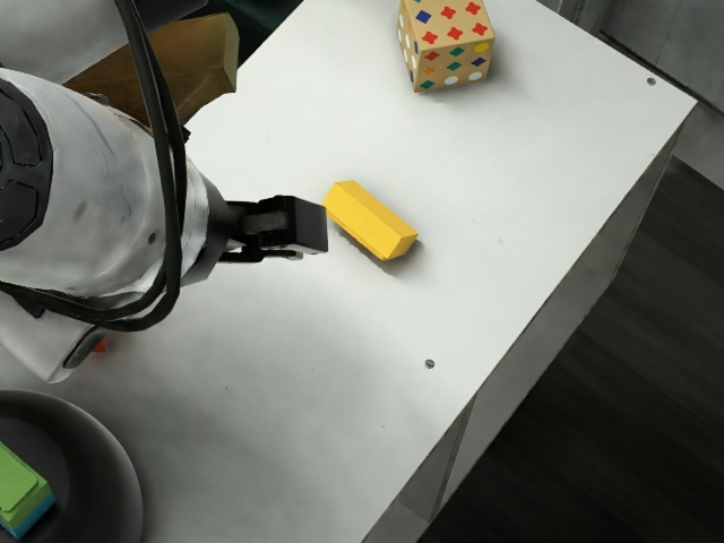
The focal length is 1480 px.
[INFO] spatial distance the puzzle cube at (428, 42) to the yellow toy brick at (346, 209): 5.6 inches
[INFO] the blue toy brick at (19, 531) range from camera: 34.8 inches
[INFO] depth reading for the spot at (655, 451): 75.1 inches
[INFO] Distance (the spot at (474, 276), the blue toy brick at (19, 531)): 14.6 inches
